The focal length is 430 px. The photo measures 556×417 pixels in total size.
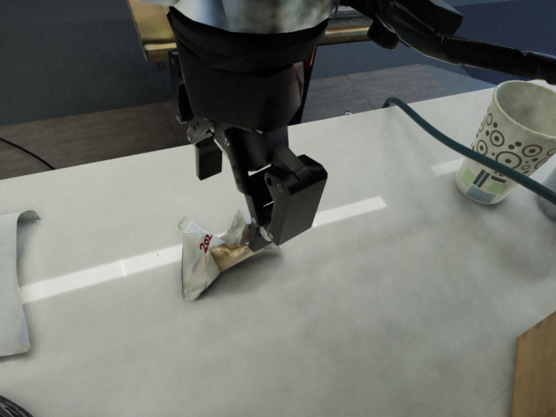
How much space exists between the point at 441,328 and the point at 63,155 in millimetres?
1558

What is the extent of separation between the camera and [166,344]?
34.2cm

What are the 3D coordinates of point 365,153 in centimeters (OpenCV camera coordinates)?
(10.5, -6.7, 51.5)

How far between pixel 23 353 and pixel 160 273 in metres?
0.118

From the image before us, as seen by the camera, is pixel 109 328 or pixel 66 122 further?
pixel 66 122

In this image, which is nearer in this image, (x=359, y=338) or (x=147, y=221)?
(x=359, y=338)

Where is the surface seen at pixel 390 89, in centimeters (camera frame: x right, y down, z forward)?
(56.0, -59.4, 212.4)

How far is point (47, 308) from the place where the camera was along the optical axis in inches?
13.68

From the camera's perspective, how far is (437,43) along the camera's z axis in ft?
0.595

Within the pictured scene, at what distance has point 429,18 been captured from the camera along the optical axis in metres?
0.209

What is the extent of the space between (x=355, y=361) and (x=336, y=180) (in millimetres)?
203

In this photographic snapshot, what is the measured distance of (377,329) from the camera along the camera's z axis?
374 millimetres

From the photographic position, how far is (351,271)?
407 millimetres

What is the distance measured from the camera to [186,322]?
14.00 inches

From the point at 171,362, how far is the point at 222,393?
0.152 feet

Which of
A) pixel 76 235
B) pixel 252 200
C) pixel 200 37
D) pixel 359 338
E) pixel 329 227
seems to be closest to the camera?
pixel 200 37

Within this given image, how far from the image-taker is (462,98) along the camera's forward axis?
24.18 inches
